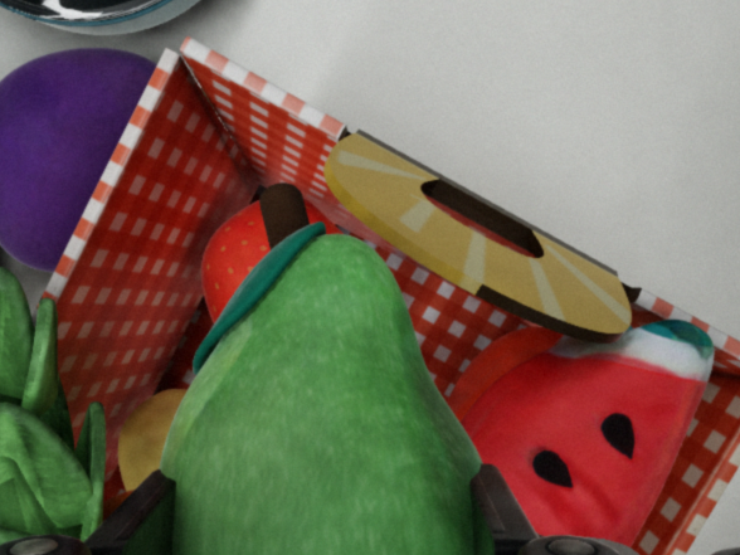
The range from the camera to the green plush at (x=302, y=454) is eleven centimetres.
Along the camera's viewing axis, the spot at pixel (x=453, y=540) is eleven centimetres out.
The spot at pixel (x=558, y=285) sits eighteen centimetres from the camera.
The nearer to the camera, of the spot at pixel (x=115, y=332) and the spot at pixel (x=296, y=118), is the spot at pixel (x=296, y=118).
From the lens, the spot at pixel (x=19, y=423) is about seventeen centimetres away.
